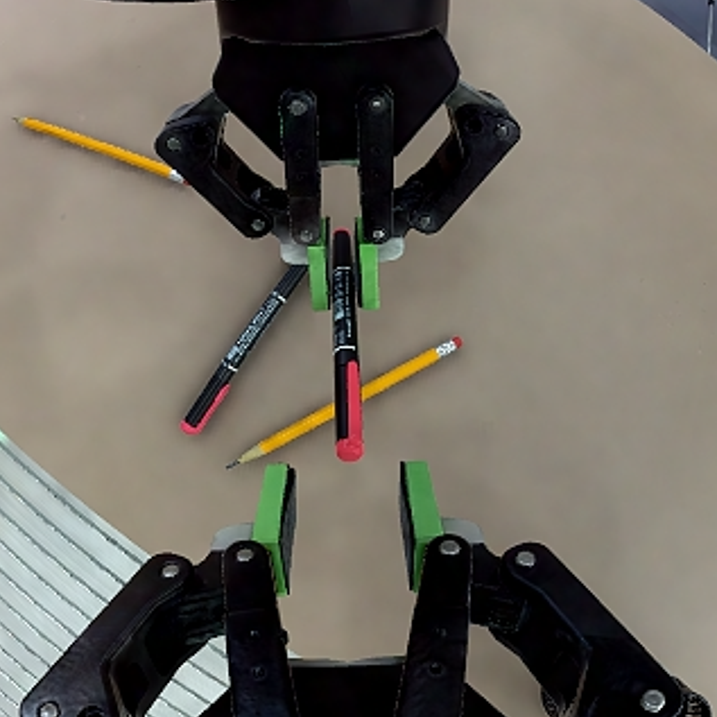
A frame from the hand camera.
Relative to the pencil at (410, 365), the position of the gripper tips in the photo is lower.
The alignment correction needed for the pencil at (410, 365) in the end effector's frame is 1.5in right and 0.7in down.
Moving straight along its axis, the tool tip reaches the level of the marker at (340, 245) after 4.7in.
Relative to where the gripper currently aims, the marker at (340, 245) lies 0.1in left and 2.2in up.
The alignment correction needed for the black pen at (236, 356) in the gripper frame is 2.5in left and 0.5in down.
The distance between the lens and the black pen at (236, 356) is 11.9in.
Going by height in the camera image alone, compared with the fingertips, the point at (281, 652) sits lower.
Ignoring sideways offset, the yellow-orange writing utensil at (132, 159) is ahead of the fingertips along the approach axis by 8.4in.
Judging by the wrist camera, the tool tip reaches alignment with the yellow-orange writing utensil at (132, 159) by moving up.
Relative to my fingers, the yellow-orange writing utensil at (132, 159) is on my left.
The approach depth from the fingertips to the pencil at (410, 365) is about 5.6in.
